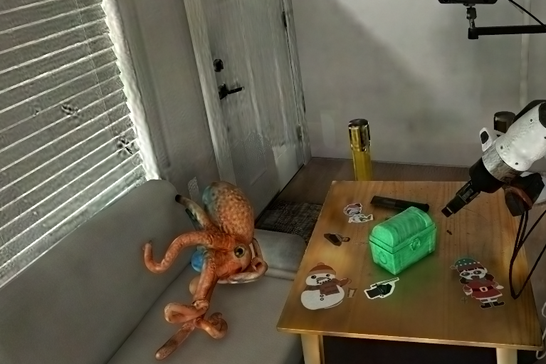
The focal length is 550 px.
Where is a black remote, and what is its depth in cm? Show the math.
Location: (389, 203)
Edge pixels: (371, 199), (429, 209)
Apparent span = sqrt((429 - 371)^2 + (209 - 199)^2) = 59 px
Physical span: about 15.5 cm
Depth = focal length * physical span / apparent span = 550 * 15.5 / 59 = 144.5 cm
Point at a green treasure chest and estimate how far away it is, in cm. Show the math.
Location: (414, 238)
Edge pixels: (373, 258), (432, 220)
Apparent span = sqrt((432 - 373)^2 + (258 - 220)^2) = 70 px
Physical span: about 15.7 cm
Depth = focal length * physical span / apparent span = 550 * 15.7 / 70 = 123.4 cm
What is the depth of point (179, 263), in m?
2.118
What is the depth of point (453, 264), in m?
1.216
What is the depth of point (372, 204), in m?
1.480
